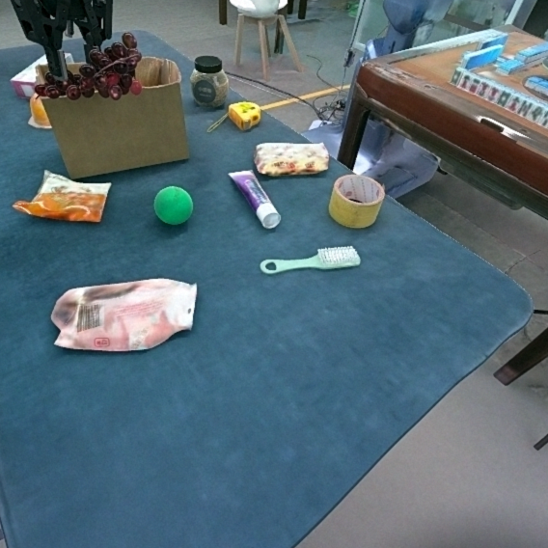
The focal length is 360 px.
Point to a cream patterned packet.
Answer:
(267, 160)

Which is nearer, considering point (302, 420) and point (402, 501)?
point (302, 420)

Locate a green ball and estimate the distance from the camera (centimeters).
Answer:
[170,205], 58.0 centimeters

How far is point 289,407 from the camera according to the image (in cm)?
43.9

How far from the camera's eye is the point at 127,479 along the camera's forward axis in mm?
378

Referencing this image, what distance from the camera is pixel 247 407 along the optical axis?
1.428 feet

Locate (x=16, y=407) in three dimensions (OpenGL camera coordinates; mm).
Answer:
(-294, -153, -414)

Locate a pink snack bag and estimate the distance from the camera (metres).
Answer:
(97, 315), 0.455 metres

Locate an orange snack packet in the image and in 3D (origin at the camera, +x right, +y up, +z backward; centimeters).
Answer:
(69, 197), at (-34.9, 13.1, -61.4)

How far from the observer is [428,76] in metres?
1.170

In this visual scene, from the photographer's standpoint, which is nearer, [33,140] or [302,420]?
[302,420]

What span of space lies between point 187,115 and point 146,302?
590mm

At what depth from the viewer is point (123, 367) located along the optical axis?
455 millimetres

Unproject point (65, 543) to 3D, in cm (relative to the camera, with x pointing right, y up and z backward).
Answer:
(-19.5, -25.2, -34.1)

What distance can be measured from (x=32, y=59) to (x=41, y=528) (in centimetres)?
118.4

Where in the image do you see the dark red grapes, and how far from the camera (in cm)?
[107,86], 50.7 cm

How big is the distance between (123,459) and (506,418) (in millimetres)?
1291

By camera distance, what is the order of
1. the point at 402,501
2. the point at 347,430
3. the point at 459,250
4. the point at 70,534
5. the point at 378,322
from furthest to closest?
the point at 402,501 > the point at 459,250 > the point at 378,322 > the point at 347,430 > the point at 70,534

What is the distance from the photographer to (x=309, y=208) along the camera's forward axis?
682 millimetres

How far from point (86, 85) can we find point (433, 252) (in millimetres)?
594

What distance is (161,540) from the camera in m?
0.349

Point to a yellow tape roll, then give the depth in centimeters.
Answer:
[370, 201], 68.7 centimeters

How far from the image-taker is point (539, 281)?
1648 mm
